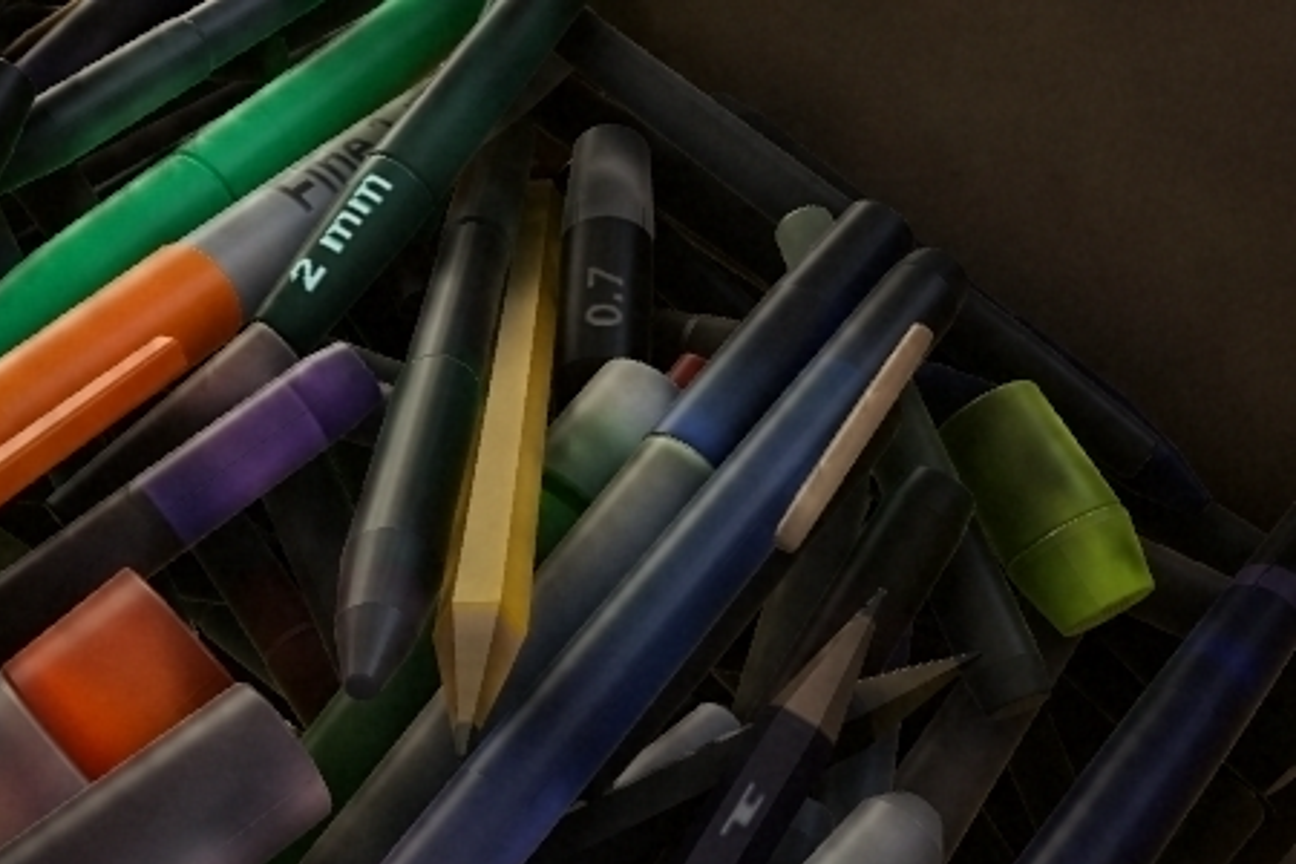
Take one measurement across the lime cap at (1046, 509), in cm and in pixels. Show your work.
True span ≈ 2.6 cm
Edge pixels: (979, 397), (1111, 616)
Span in pixels = √((1111 - 979)² + (616 - 397)²) = 256 px
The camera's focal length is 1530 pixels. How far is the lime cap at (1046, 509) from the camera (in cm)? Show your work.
Distance = focal length × true span / span in pixels = 1530 × 2.6 / 256 = 15.5 cm
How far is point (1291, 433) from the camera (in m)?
0.19
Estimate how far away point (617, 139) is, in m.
0.20
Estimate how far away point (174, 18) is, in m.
0.18
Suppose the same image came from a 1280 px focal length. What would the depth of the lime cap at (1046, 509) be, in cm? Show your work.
Distance = focal length × true span / span in pixels = 1280 × 2.6 / 256 = 13.0 cm
